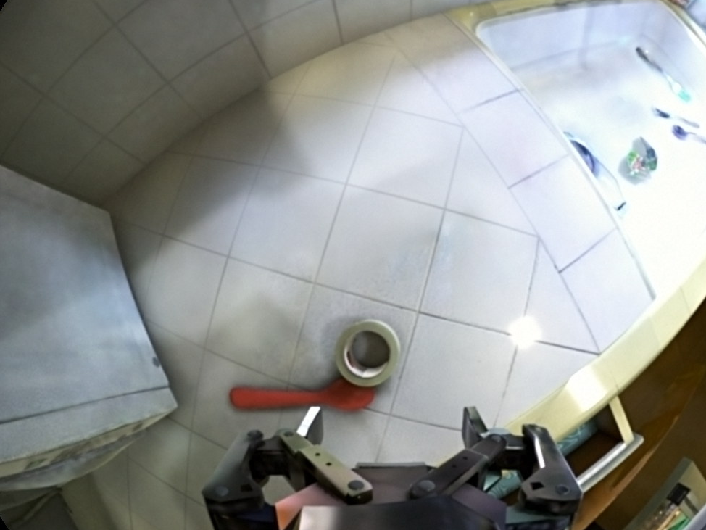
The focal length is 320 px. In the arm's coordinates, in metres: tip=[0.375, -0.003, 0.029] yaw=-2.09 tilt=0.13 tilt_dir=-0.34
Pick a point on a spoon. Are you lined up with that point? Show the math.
Spoon: at (350, 399)
Spot straight below the gripper: (395, 380)
Gap right in the picture: about -0.043 m
Gap up in the picture: about -0.018 m
Picture right, in the arm's axes = (cos(yaw), sin(yaw)) = (cos(-2.09), sin(-2.09)) = (-0.496, -0.868)
Picture up, in the arm's axes = (-sin(yaw), cos(yaw)) = (0.868, -0.496)
Move = gap right * picture right + gap up * picture up = -0.043 * (-0.496, -0.868) + (-0.018) * (0.868, -0.496) = (0.006, 0.046) m
Goal = tip + move = (0.375, -0.003) + (0.006, 0.046) = (0.381, 0.043) m
Distance to move = sqrt(0.006^2 + 0.046^2) = 0.046 m
Lined up (within 0.02 m)? 0.046 >= 0.02, so no
